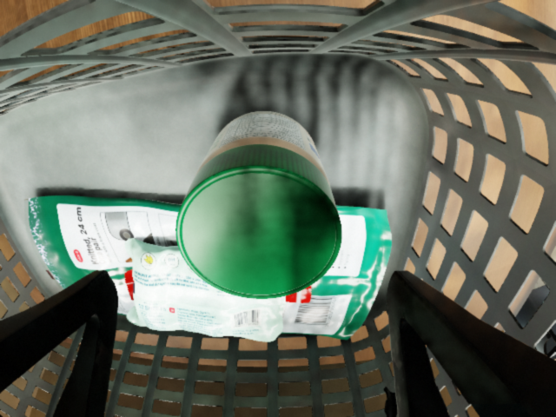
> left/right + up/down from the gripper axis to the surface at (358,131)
right: 60 mm / up: 28 mm
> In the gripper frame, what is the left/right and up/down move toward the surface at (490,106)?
right: 184 mm / up: 55 mm
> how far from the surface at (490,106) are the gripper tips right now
approx. 233 mm
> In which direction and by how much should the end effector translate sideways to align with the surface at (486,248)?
right: 110 mm
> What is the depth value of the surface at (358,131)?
approx. 168 mm
